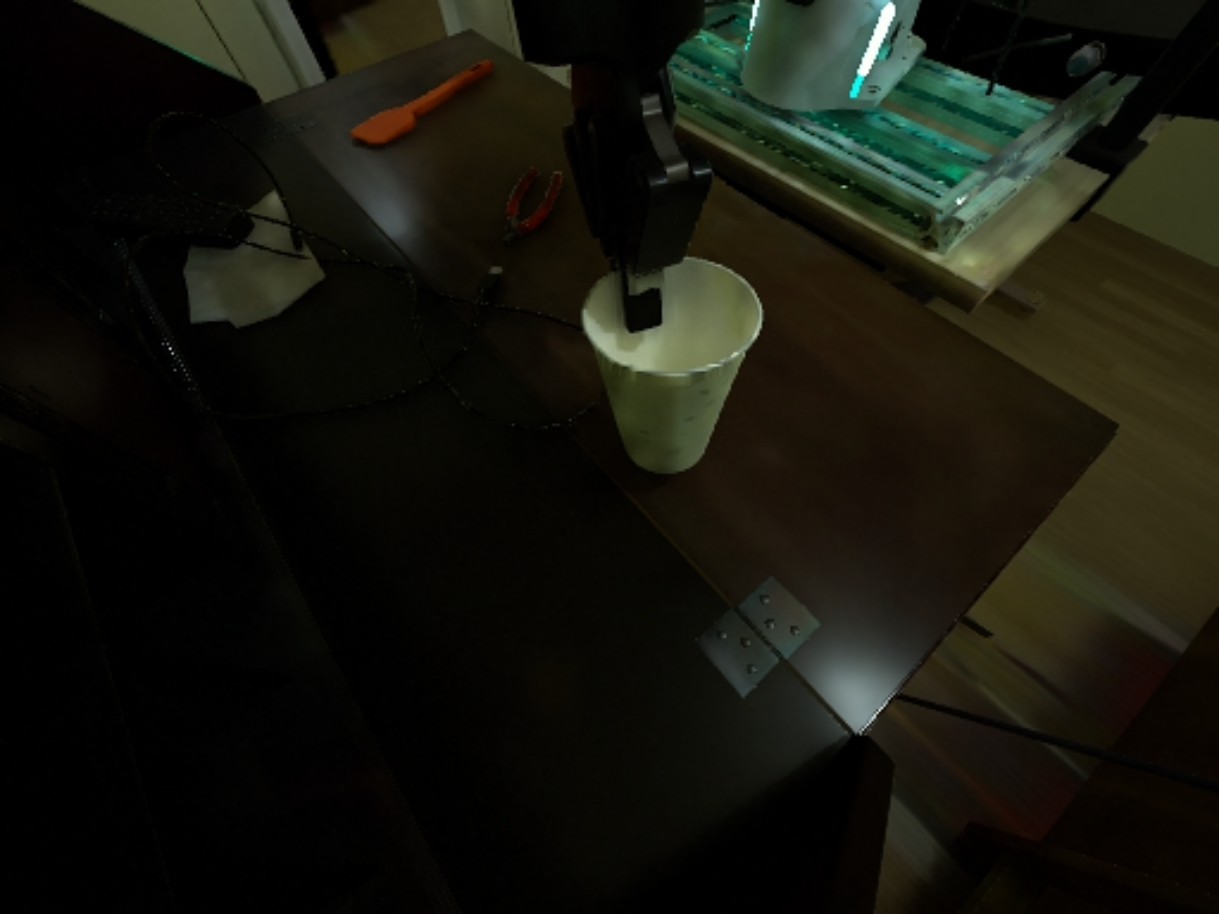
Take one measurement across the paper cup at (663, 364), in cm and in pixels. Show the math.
Physical span ≈ 8.3 cm
Edges: (604, 385), (759, 331)
Span in pixels = √((759 − 604)² + (385 − 331)²) = 164 px
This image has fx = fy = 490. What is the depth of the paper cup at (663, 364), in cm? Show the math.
Distance from the camera = focal length × physical span ÷ span in pixels = 490 × 8.3 ÷ 164 = 24.8 cm
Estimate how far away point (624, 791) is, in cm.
27.4
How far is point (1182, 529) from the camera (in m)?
1.13
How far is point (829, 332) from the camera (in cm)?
43.3
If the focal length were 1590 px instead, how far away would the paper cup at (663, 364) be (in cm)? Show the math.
Distance from the camera = focal length × physical span ÷ span in pixels = 1590 × 8.3 ÷ 164 = 80.5 cm
